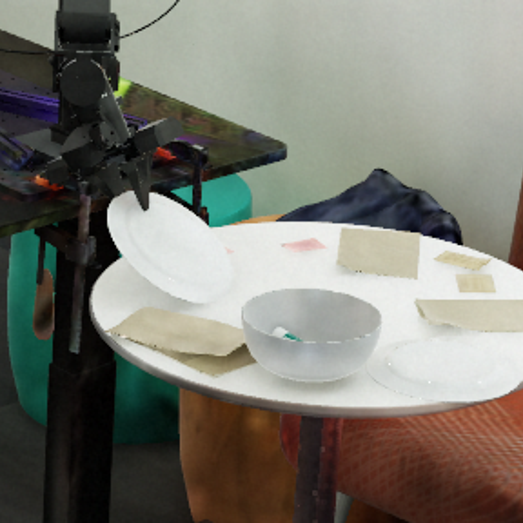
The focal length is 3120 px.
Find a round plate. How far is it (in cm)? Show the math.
Pixel: (160, 240)
Endpoints: (119, 196), (221, 298)
Apparent size = sqrt((221 - 119)**2 + (298 - 196)**2) = 144 px
Physical size ~ 18.6 cm
Depth = focal length * physical size / apparent size = 3120 * 18.6 / 144 = 403.0 cm
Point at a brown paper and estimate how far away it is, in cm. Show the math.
Pixel: (400, 258)
Endpoints: (338, 247), (419, 256)
Apparent size = sqrt((419 - 338)**2 + (256 - 247)**2) = 81 px
Physical size ~ 10.8 cm
Depth = focal length * physical size / apparent size = 3120 * 10.8 / 81 = 416.0 cm
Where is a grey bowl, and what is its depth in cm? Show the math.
Pixel: (340, 342)
Endpoints: (243, 335), (379, 335)
Apparent size = 379 - 243 = 136 px
Physical size ~ 16.2 cm
Depth = focal length * physical size / apparent size = 3120 * 16.2 / 136 = 371.6 cm
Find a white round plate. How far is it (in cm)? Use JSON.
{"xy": [460, 364], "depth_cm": 377.6}
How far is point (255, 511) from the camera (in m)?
4.777
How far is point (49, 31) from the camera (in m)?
5.743
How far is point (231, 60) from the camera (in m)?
5.407
